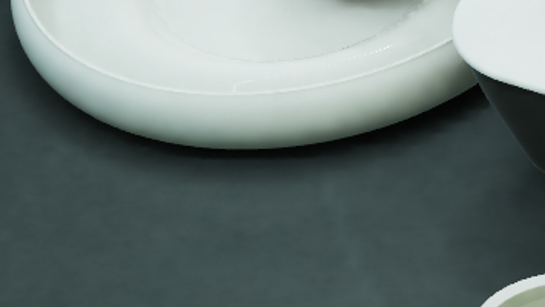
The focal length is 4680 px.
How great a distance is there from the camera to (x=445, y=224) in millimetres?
800

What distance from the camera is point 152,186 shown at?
82.0cm

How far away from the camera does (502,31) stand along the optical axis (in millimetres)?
784

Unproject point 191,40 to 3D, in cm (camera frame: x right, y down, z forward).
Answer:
(-1.5, -2.0, 84.8)

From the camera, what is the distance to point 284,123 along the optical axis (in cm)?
81.5

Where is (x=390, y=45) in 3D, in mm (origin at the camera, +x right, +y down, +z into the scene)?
(21, -19, 833)

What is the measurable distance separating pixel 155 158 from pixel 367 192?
41mm

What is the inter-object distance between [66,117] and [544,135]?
0.331 ft

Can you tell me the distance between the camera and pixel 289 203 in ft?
2.661

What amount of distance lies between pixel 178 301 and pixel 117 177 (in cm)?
3.8

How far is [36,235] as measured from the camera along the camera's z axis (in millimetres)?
814

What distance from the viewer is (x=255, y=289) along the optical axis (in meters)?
0.794

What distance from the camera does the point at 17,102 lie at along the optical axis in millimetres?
846

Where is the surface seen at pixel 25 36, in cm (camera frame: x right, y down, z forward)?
(-4.5, -2.1, 84.4)

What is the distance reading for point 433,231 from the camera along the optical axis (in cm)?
79.9
